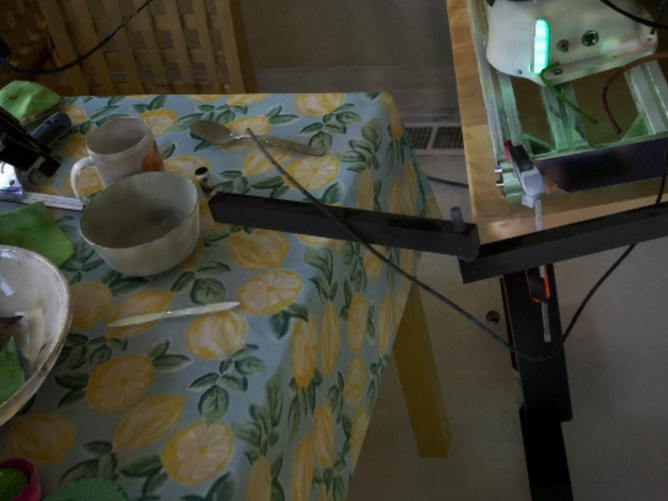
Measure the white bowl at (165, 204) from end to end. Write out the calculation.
True span ≈ 14.4 cm
Edges: (78, 223), (198, 223)
Span in the image = 198 − 78 = 120 px
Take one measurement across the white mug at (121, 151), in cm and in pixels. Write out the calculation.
True span ≈ 11.2 cm
Edges: (71, 174), (154, 138)
Span in the image = √((154 − 71)² + (174 − 138)²) = 90 px
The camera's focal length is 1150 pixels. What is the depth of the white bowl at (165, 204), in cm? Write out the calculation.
Depth = focal length × true span / span in the image = 1150 × 14.4 / 120 = 138.0 cm
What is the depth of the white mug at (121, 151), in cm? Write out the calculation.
Depth = focal length × true span / span in the image = 1150 × 11.2 / 90 = 143.1 cm
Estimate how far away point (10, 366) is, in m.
1.246
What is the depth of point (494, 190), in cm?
139.1
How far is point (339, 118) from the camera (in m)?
1.572
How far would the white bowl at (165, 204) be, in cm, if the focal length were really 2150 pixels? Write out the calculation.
Depth = focal length × true span / span in the image = 2150 × 14.4 / 120 = 258.0 cm
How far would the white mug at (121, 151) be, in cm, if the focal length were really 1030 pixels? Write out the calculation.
Depth = focal length × true span / span in the image = 1030 × 11.2 / 90 = 128.2 cm
